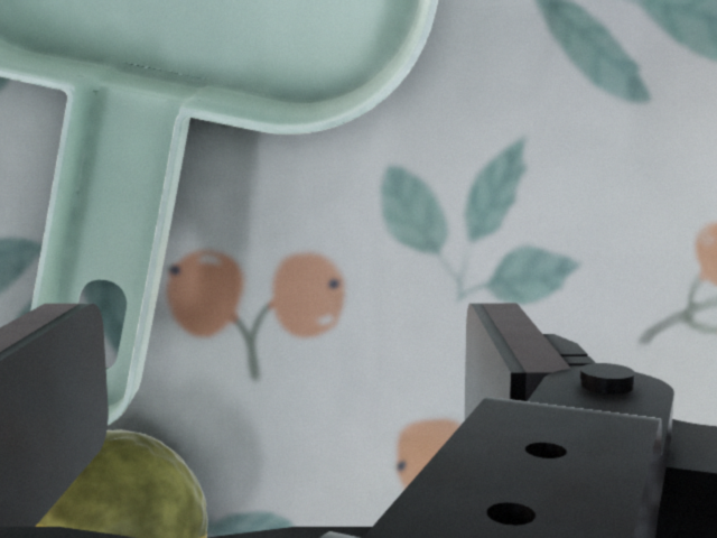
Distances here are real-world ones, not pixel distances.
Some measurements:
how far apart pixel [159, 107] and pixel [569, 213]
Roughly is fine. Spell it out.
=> eleven centimetres
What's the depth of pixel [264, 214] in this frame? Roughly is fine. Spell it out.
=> twenty-three centimetres
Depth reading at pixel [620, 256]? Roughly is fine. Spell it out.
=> twenty-three centimetres
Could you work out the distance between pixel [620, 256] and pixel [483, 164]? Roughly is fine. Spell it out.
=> five centimetres
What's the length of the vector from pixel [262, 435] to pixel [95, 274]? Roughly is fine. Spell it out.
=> seven centimetres
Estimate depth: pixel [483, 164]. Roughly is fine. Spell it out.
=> twenty-three centimetres
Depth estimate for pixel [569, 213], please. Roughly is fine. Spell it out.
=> twenty-three centimetres
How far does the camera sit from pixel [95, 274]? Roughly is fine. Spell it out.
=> twenty-one centimetres
